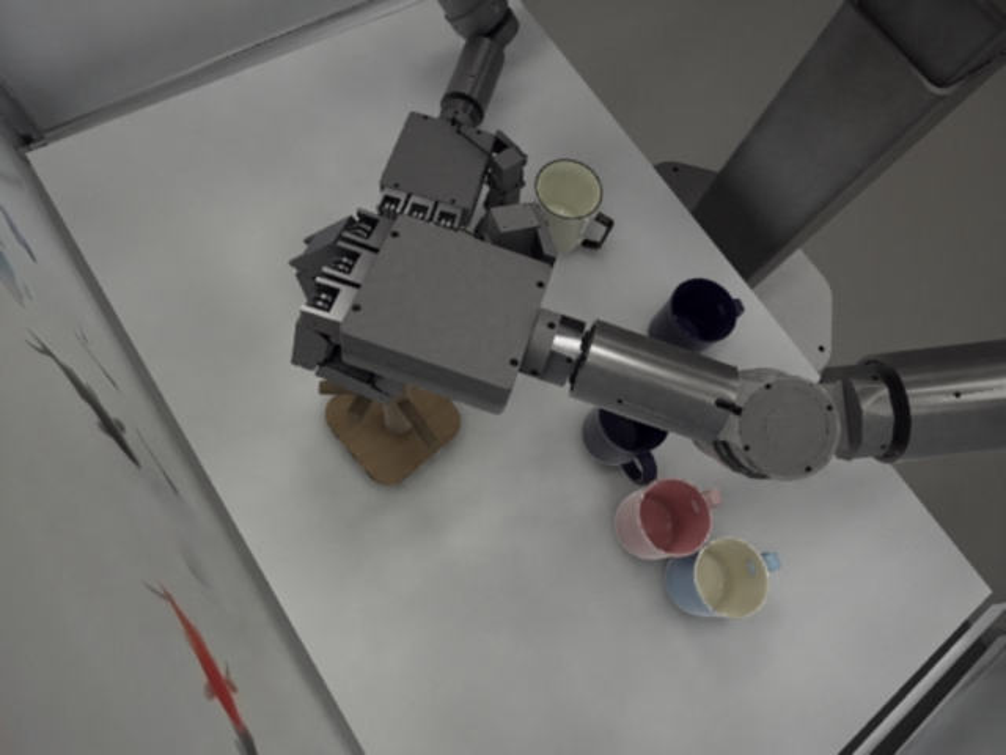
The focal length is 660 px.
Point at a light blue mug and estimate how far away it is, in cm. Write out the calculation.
Location: (719, 574)
Endpoints: (704, 616), (734, 538)
Span in the image = √((734 - 704)² + (616 - 538)²) = 84 px
Actual span ≈ 8.8 cm
Depth = focal length · actual span / span in the image = 660 · 8.8 / 84 = 69.1 cm
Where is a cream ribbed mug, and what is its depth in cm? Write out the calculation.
Location: (555, 184)
Endpoints: (550, 162), (595, 249)
Span in the image = √((595 - 550)² + (249 - 162)²) = 98 px
Actual span ≈ 12.4 cm
Depth = focal length · actual span / span in the image = 660 · 12.4 / 98 = 83.5 cm
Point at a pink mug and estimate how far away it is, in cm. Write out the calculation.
Location: (668, 526)
Endpoints: (619, 508), (710, 530)
Span in the image = √((710 - 619)² + (530 - 508)²) = 94 px
Actual span ≈ 10.0 cm
Depth = focal length · actual span / span in the image = 660 · 10.0 / 94 = 70.2 cm
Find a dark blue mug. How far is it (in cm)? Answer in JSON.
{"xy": [695, 324], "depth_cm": 85.4}
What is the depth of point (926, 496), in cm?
164.7
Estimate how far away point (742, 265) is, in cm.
97.2
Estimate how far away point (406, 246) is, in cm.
40.0
